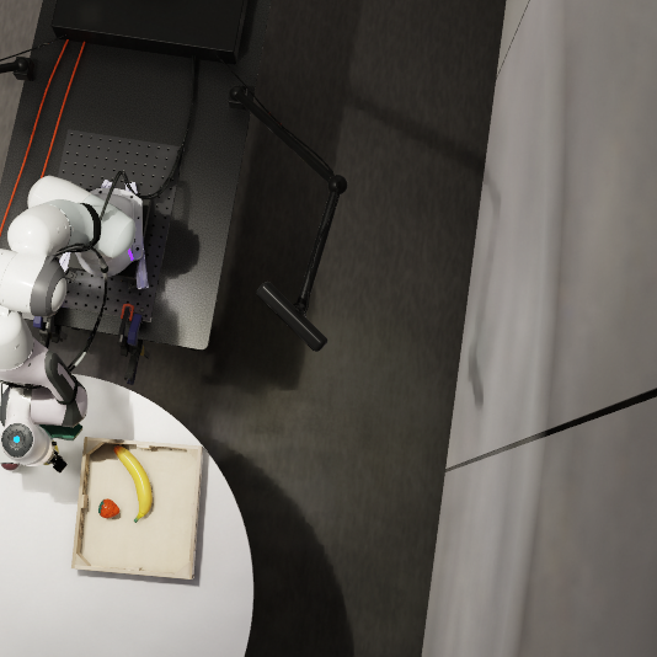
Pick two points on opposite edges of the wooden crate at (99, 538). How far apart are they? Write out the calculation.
Physical size ~ 30.1 cm
Edge pixels: (132, 574), (143, 441)
Size in pixels = sqrt((143 - 132)**2 + (574 - 441)**2) = 133 px
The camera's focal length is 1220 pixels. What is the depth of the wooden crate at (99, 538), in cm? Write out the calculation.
Distance = focal length * physical size / size in pixels = 1220 * 30.1 / 133 = 276.1 cm
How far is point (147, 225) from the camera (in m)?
3.047
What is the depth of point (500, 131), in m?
3.494
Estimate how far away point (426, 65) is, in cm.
389.5
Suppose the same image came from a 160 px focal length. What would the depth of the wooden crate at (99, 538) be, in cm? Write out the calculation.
Distance = focal length * physical size / size in pixels = 160 * 30.1 / 133 = 36.2 cm
